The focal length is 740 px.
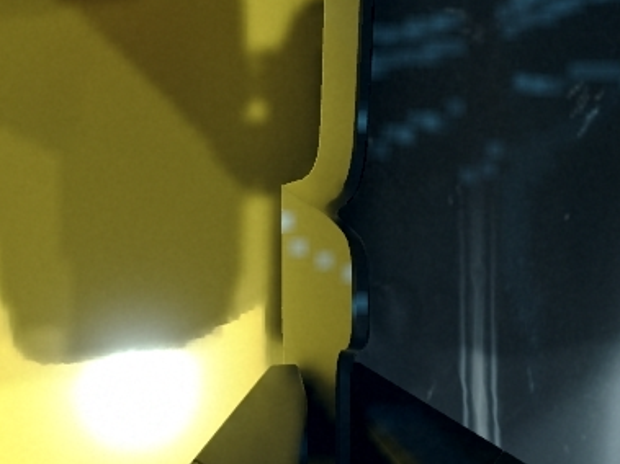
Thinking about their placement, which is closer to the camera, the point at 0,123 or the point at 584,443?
the point at 0,123

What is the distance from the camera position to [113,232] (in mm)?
126

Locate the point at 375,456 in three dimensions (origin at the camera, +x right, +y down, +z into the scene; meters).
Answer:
(0.007, 0.024, 0.081)

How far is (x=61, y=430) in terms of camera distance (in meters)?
0.130

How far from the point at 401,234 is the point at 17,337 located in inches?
2.72

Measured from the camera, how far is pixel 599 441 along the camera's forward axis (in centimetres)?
14.7

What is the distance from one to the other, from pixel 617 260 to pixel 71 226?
100mm

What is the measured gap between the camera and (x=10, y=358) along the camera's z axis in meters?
0.126

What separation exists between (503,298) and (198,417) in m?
0.059

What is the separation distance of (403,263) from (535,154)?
0.031 m

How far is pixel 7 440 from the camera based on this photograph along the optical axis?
0.420 feet

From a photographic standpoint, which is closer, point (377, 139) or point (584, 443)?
point (377, 139)

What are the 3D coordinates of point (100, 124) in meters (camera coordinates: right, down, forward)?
(-0.036, -0.018, 0.123)

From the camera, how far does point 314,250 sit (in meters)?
0.091

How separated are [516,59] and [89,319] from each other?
0.086m

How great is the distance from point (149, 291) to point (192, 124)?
0.100 ft

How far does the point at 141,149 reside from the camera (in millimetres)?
125

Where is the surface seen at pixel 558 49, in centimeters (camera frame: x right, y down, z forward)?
(4.3, -3.1, 13.1)

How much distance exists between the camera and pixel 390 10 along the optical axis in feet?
0.394

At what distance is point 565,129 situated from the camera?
5.28 inches
